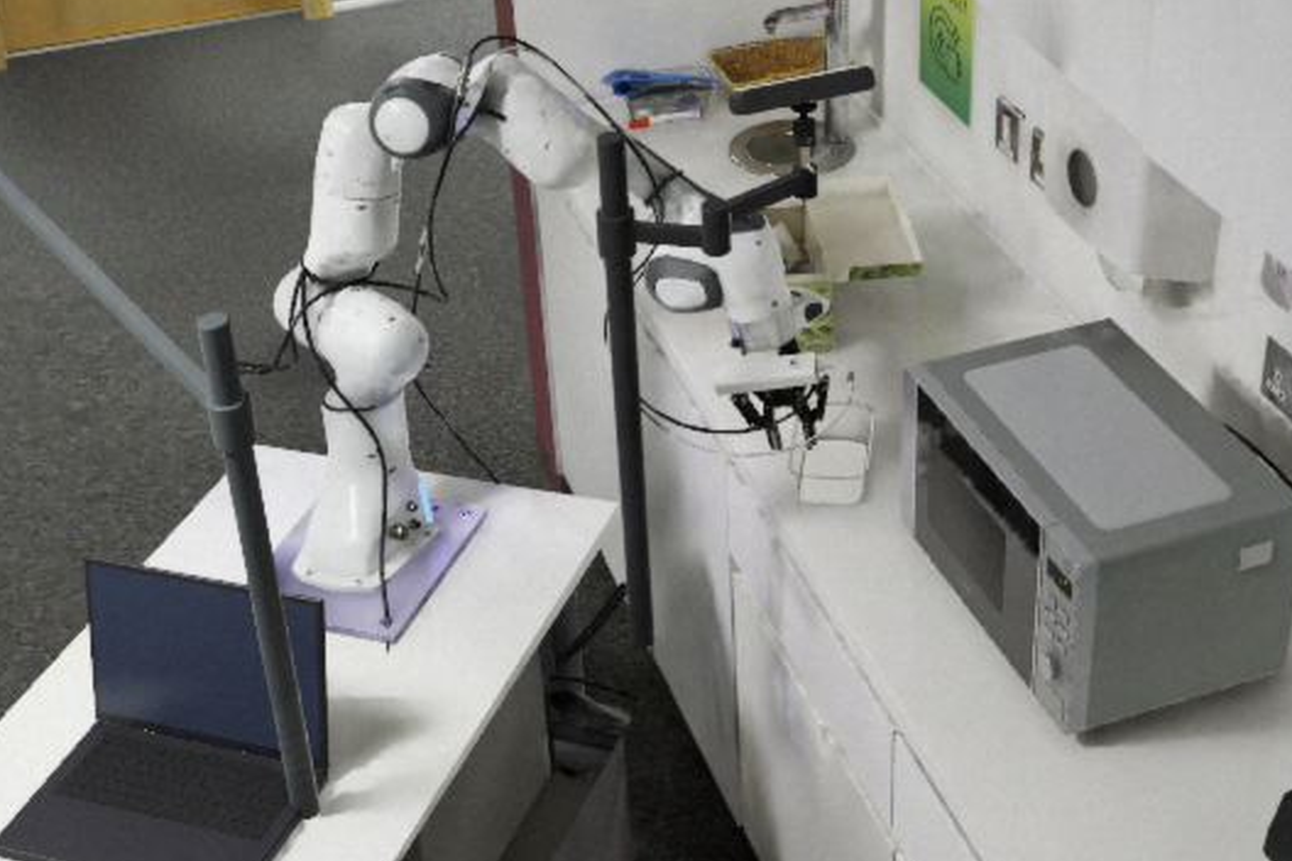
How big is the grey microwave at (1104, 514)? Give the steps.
Real size ≈ 49.7 cm
Endpoints: (979, 350), (1234, 684)
Size in the image = sqrt((1234 - 979)^2 + (684 - 350)^2) = 420 px
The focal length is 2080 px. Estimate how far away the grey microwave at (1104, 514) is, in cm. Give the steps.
Distance from the camera = focal length * real size / size in the image = 2080 * 49.7 / 420 = 246.1 cm
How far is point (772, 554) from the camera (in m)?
2.79
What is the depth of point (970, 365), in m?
2.52
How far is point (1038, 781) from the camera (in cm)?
228.3
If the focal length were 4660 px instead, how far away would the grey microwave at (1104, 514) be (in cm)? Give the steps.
Distance from the camera = focal length * real size / size in the image = 4660 * 49.7 / 420 = 551.4 cm
